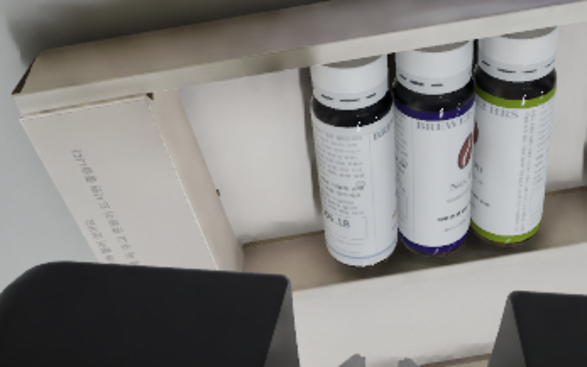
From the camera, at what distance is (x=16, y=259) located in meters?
0.276

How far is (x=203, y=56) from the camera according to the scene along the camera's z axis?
0.196m

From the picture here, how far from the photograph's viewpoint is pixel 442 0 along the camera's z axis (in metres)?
0.193

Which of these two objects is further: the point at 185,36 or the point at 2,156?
the point at 2,156

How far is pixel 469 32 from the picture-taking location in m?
0.185

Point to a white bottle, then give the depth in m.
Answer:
(369, 137), 0.208 m

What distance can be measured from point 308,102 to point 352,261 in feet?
0.174

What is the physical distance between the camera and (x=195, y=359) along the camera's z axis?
1.89 inches

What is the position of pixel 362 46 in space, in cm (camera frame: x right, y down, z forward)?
(1.8, -3.5, 18.8)

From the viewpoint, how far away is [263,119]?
0.234 metres

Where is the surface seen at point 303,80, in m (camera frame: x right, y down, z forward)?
(0.003, -0.031, 0.224)

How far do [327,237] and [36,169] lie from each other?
0.096m

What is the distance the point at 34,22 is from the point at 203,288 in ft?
0.597

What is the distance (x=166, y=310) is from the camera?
0.051 meters

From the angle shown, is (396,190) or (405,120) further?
(396,190)

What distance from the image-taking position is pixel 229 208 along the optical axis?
25.9 cm

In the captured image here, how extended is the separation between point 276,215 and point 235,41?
8.0cm
